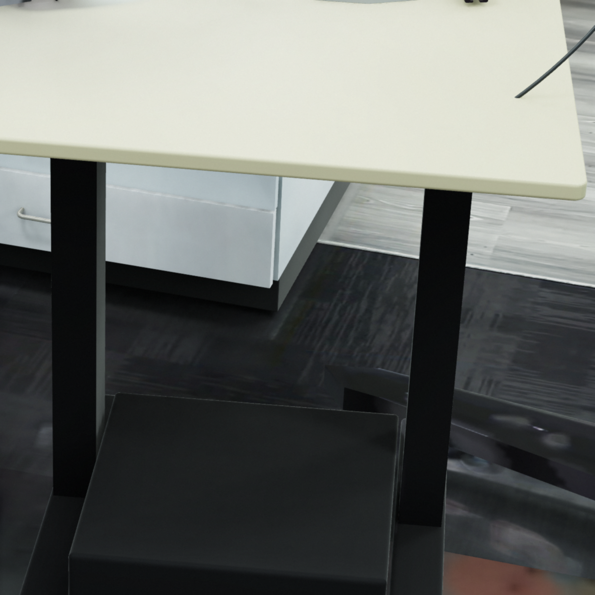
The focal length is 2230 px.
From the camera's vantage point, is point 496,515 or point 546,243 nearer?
point 496,515

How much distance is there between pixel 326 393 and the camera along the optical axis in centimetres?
364.1

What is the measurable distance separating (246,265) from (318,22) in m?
1.002

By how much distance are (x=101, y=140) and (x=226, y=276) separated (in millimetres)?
1313

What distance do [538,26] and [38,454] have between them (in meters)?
1.127

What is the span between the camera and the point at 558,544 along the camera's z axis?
329.4cm

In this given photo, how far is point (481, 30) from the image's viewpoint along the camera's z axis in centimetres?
274.6

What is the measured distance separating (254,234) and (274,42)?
100.7 cm

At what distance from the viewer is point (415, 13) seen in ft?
9.138

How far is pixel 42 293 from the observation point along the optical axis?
3.891m

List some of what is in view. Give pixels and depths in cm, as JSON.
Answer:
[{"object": "white bottom drawer", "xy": [201, 222], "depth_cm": 368.4}]

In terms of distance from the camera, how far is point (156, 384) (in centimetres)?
363.9

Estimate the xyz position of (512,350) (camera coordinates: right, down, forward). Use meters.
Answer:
(0.366, 0.090, 3.795)

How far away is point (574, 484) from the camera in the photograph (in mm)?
3222

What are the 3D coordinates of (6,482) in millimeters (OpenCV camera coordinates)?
(-439, 279, 3366)

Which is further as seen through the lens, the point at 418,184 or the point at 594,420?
the point at 594,420

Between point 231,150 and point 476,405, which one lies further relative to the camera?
point 476,405

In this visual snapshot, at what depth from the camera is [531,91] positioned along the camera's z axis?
2.588 m
